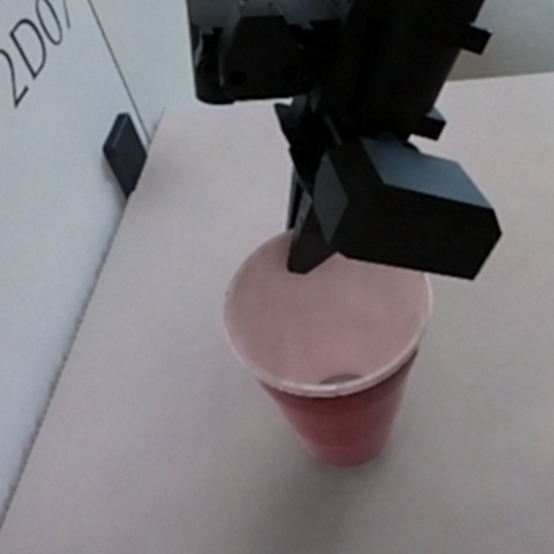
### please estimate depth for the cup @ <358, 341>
The cup @ <358, 341> sits about 14.6 inches away.

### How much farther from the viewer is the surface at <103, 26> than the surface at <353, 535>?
By about 7.4 inches.

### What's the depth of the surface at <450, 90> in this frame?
Roughly 22.9 inches.

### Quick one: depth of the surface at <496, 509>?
I'd say 13.6 inches.

